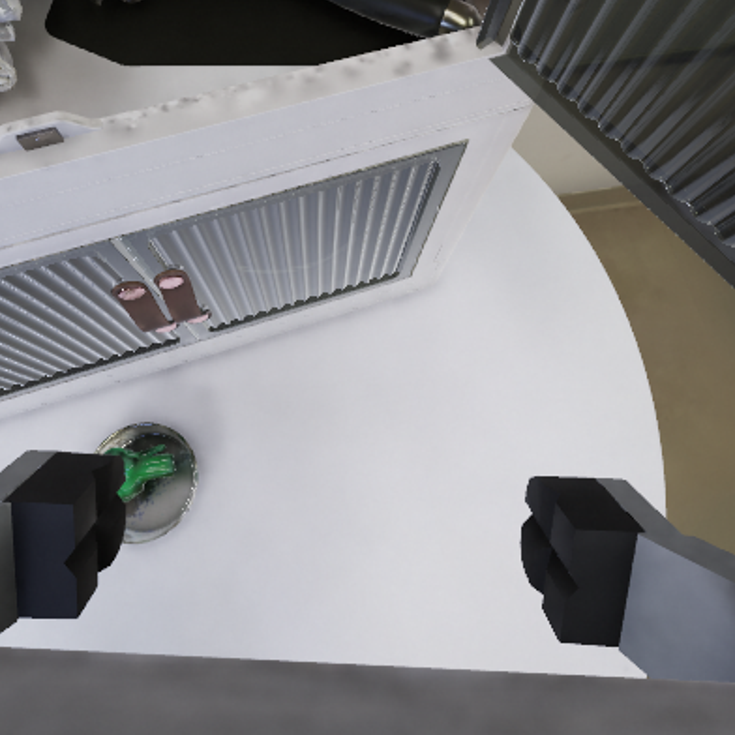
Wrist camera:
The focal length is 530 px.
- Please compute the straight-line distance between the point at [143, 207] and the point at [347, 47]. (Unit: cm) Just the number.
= 13.4
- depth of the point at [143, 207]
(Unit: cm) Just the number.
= 23.7
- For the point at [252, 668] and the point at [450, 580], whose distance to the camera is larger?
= point at [450, 580]
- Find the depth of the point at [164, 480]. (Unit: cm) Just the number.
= 47.1
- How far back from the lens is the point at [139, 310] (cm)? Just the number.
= 32.9
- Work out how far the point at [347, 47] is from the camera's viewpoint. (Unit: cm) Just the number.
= 25.5
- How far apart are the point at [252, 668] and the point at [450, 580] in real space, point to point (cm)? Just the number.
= 46.9
